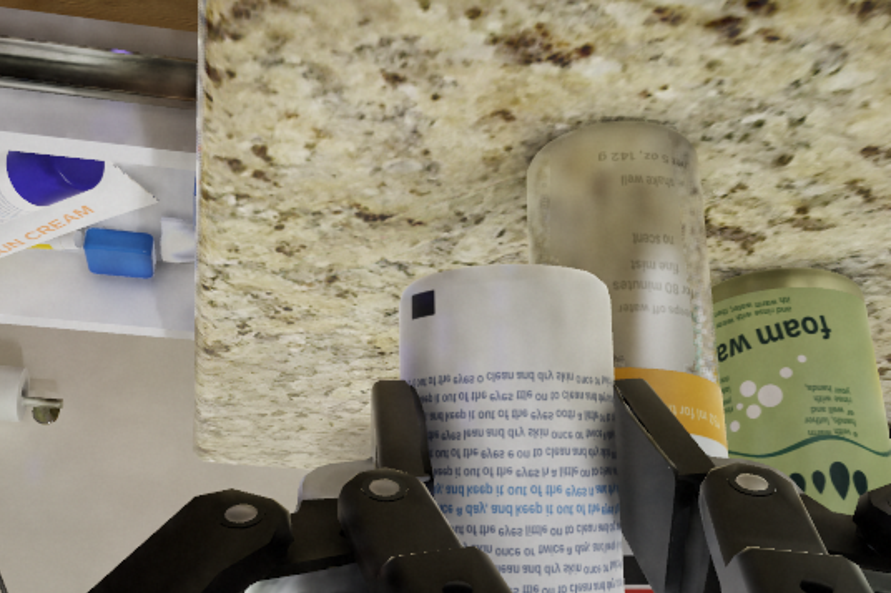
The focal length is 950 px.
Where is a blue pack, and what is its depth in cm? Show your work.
Pixel: (140, 258)
Edge pixels: (83, 249), (155, 256)
Size in pixels = √((155 − 83)² + (256 − 249)²) = 72 px
Real size ≈ 4.6 cm
Distance from the camera = focal length × real size / size in pixels = 950 × 4.6 / 72 = 60.7 cm
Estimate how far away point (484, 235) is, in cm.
35.0
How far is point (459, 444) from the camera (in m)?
0.153
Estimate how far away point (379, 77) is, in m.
0.265
